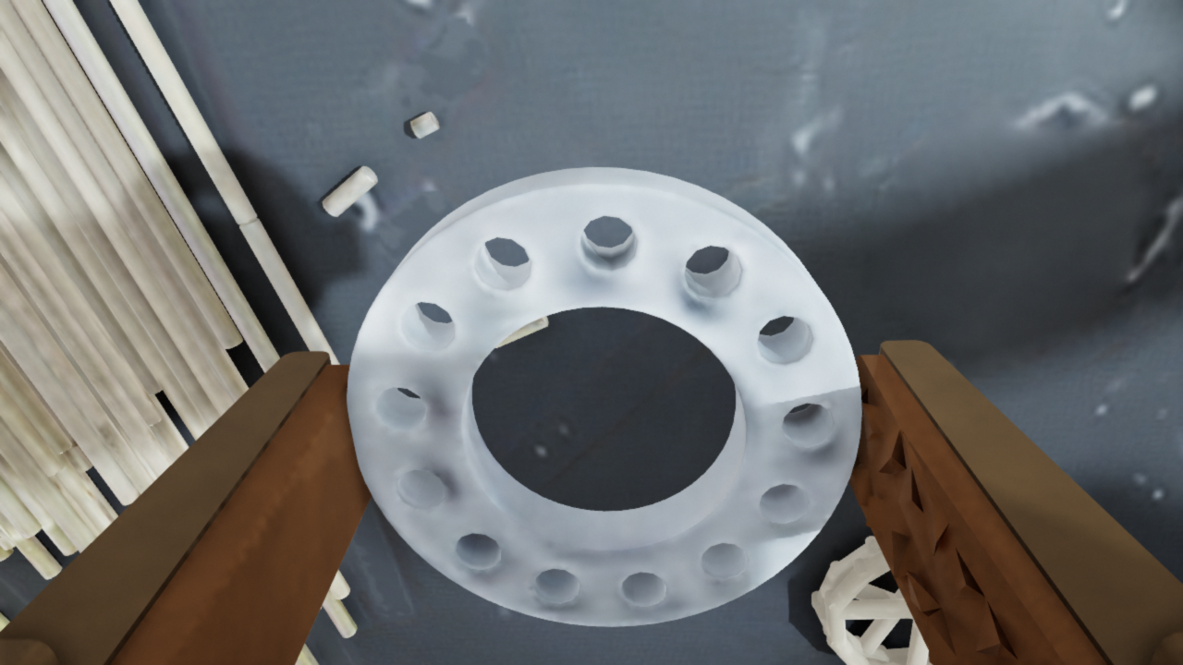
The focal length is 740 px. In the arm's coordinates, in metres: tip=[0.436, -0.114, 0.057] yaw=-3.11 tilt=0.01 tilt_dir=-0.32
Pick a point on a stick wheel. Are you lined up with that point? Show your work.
Stick wheel: at (847, 608)
Going straight down, the gripper lands at: (611, 157)
Error right in the picture ≈ 0.064 m
Error up in the picture ≈ -0.125 m
Picture right, in the arm's axes = (cos(yaw), sin(yaw)) = (cos(-3.11), sin(-3.11)) = (-1.000, -0.032)
Picture up, in the arm's axes = (-sin(yaw), cos(yaw)) = (0.032, -1.000)
Move = error right · picture right + error up · picture up = 0.064 · (-1.000, -0.032) + (-0.125) · (0.032, -1.000) = (-0.068, 0.123) m
Target = tip + move = (0.436, -0.114) + (-0.068, 0.123) = (0.368, 0.009) m
Length of the move = √((-0.068)² + 0.123²) = 0.141 m
Lined up (within 0.02 m)? 0.141 ≥ 0.02, so no
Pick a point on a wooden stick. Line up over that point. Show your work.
Wooden stick: at (46, 491)
Going straight down, the gripper lands at: (611, 157)
Error right in the picture ≈ -0.149 m
Error up in the picture ≈ -0.081 m
Picture right, in the arm's axes = (cos(yaw), sin(yaw)) = (cos(-3.11), sin(-3.11)) = (-1.000, -0.032)
Picture up, in the arm's axes = (-sin(yaw), cos(yaw)) = (0.032, -1.000)
Move = error right · picture right + error up · picture up = -0.149 · (-1.000, -0.032) + (-0.081) · (0.032, -1.000) = (0.146, 0.086) m
Target = tip + move = (0.436, -0.114) + (0.146, 0.086) = (0.582, -0.028) m
Length of the move = √(0.146² + 0.086²) = 0.169 m
Lined up before the move (within 0.02 m)? 0.169 ≥ 0.02, so no
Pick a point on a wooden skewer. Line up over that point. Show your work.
Wooden skewer: at (128, 11)
Going straight down, the gripper lands at: (611, 157)
Error right in the picture ≈ -0.099 m
Error up in the picture ≈ 0.033 m
Picture right, in the arm's axes = (cos(yaw), sin(yaw)) = (cos(-3.11), sin(-3.11)) = (-1.000, -0.032)
Picture up, in the arm's axes = (-sin(yaw), cos(yaw)) = (0.032, -1.000)
Move = error right · picture right + error up · picture up = -0.099 · (-1.000, -0.032) + 0.033 · (0.032, -1.000) = (0.100, -0.030) m
Target = tip + move = (0.436, -0.114) + (0.100, -0.030) = (0.536, -0.144) m
Length of the move = √(0.100² + (-0.030)²) = 0.104 m
Lined up before the move (within 0.02 m)? 0.104 ≥ 0.02, so no
